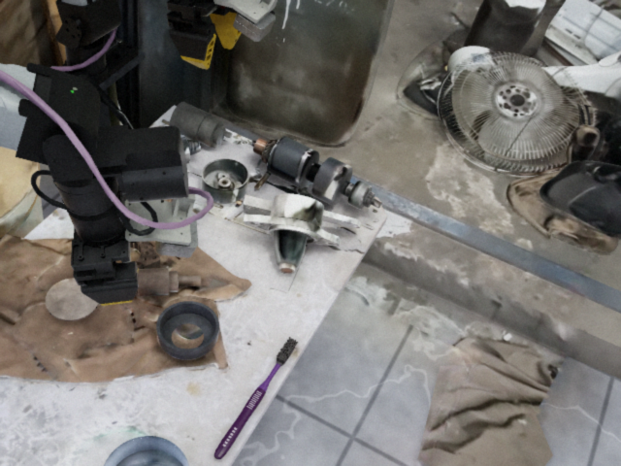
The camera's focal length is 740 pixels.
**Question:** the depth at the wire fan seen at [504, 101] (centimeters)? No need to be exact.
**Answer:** Depth: 184 cm.

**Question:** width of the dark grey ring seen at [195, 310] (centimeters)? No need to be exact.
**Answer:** Best guess: 8 cm.

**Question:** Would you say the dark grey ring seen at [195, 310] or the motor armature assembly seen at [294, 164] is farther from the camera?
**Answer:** The farther one is the motor armature assembly.

